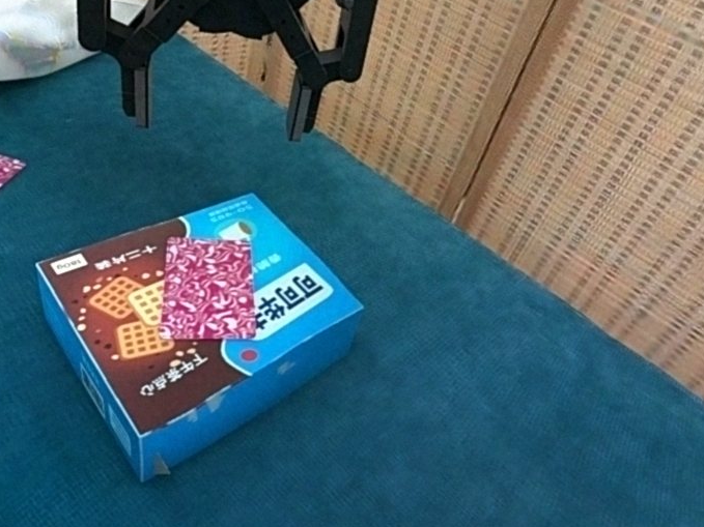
(1) From where the camera is, is the white plastic bag @ (23, 7) the more distant one compared to the cookie box @ (170, 398)? Answer yes or no.
Solution: Yes
(2) Is the spot at pixel (240, 329) more distant from the camera than 800 millimetres? Answer yes or no.
Solution: No
(3) Where along the depth axis is the playing card @ (224, 275), counting from the camera, in mm?
Solution: Roughly 386 millimetres
